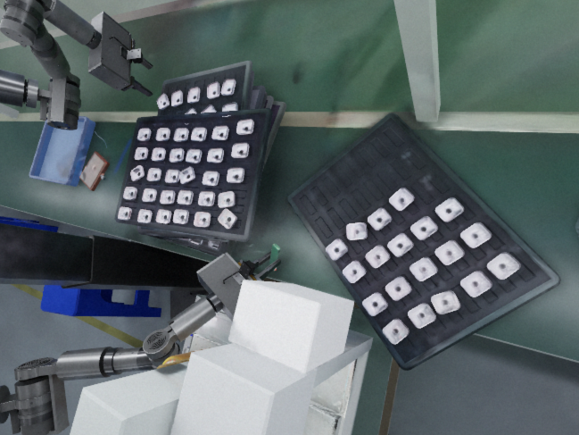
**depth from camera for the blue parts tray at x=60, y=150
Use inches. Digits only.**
51.0

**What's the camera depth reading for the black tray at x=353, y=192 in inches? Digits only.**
30.7

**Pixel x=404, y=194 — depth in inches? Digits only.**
28.8

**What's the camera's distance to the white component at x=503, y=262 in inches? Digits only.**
25.3

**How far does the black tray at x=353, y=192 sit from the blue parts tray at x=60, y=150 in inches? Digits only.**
47.3

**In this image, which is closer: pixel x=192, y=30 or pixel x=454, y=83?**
pixel x=454, y=83

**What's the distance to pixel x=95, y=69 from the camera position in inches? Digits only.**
28.9

